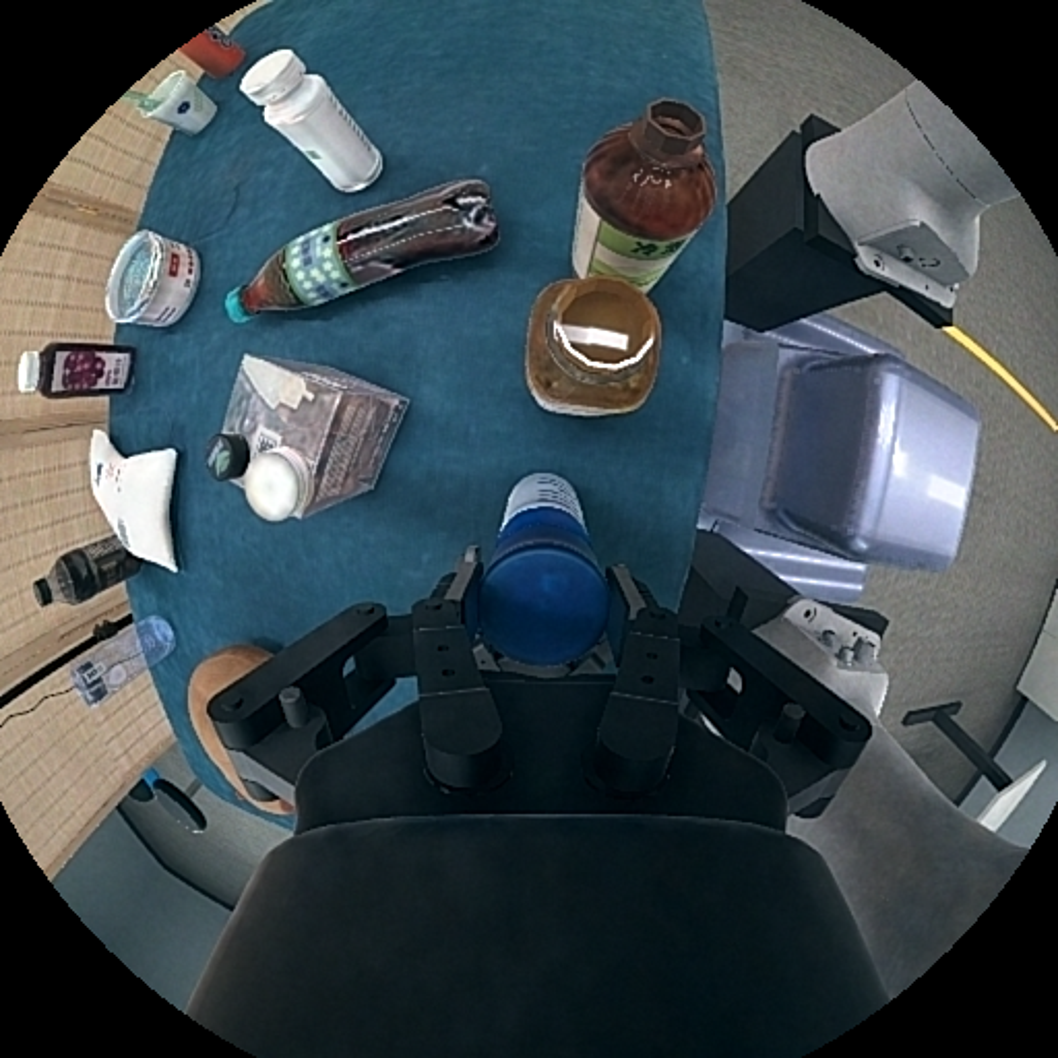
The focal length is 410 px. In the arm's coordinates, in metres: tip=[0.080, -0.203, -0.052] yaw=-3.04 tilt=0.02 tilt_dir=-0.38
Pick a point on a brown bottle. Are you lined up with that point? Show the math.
Brown bottle: at (649, 211)
Where the gripper would land: (544, 574)
Offset right in the picture ≈ 0.041 m
Offset up in the picture ≈ 0.162 m
Picture right, in the arm's axes = (cos(yaw), sin(yaw)) = (cos(-3.04), sin(-3.04)) = (-0.995, -0.101)
Picture up, in the arm's axes = (-sin(yaw), cos(yaw)) = (0.101, -0.995)
Move = offset right · picture right + offset up · picture up = 0.041 · (-0.995, -0.101) + 0.162 · (0.101, -0.995) = (-0.024, -0.165) m
New position = tip + move = (0.080, -0.203) + (-0.024, -0.165) = (0.056, -0.368) m
Length of the move = √((-0.024)² + (-0.165)²) = 0.167 m
Lined up (within 0.02 m)? 0.167 ≥ 0.02, so no
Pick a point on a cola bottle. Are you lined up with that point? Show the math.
Cola bottle: at (426, 234)
Where the gripper would land: (544, 574)
Offset right in the picture ≈ -0.088 m
Offset up in the picture ≈ 0.197 m
Picture right, in the arm's axes = (cos(yaw), sin(yaw)) = (cos(-3.04), sin(-3.04)) = (-0.995, -0.101)
Picture up, in the arm's axes = (-sin(yaw), cos(yaw)) = (0.101, -0.995)
Move = offset right · picture right + offset up · picture up = -0.088 · (-0.995, -0.101) + 0.197 · (0.101, -0.995) = (0.107, -0.187) m
New position = tip + move = (0.080, -0.203) + (0.107, -0.187) = (0.187, -0.390) m
Length of the move = √(0.107² + (-0.187)²) = 0.215 m
Lined up (within 0.02 m)? 0.215 ≥ 0.02, so no
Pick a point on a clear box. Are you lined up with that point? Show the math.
Clear box: at (344, 447)
Where the gripper would land: (544, 574)
Offset right in the picture ≈ -0.129 m
Offset up in the picture ≈ 0.047 m
Picture right, in the arm's axes = (cos(yaw), sin(yaw)) = (cos(-3.04), sin(-3.04)) = (-0.995, -0.101)
Picture up, in the arm's axes = (-sin(yaw), cos(yaw)) = (0.101, -0.995)
Move = offset right · picture right + offset up · picture up = -0.129 · (-0.995, -0.101) + 0.047 · (0.101, -0.995) = (0.133, -0.034) m
New position = tip + move = (0.080, -0.203) + (0.133, -0.034) = (0.213, -0.237) m
Length of the move = √(0.133² + (-0.034)²) = 0.137 m
Lined up (within 0.02 m)? 0.137 ≥ 0.02, so no
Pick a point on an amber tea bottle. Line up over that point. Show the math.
Amber tea bottle: at (602, 325)
Where the gripper would land: (544, 574)
Offset right in the picture ≈ 0.018 m
Offset up in the picture ≈ 0.101 m
Picture right, in the arm's axes = (cos(yaw), sin(yaw)) = (cos(-3.04), sin(-3.04)) = (-0.995, -0.101)
Picture up, in the arm's axes = (-sin(yaw), cos(yaw)) = (0.101, -0.995)
Move = offset right · picture right + offset up · picture up = 0.018 · (-0.995, -0.101) + 0.101 · (0.101, -0.995) = (-0.008, -0.102) m
New position = tip + move = (0.080, -0.203) + (-0.008, -0.102) = (0.072, -0.305) m
Length of the move = √((-0.008)² + (-0.102)²) = 0.102 m
Lined up to begin with (within 0.02 m)? 0.102 ≥ 0.02, so no
